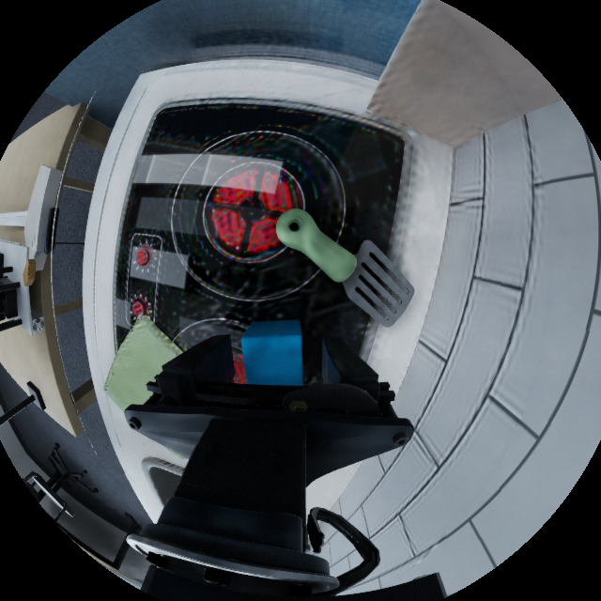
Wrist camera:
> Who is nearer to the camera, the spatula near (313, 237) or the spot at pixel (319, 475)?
spot at pixel (319, 475)
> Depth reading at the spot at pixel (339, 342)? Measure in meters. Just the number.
0.109
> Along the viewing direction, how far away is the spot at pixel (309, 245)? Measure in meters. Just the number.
0.113
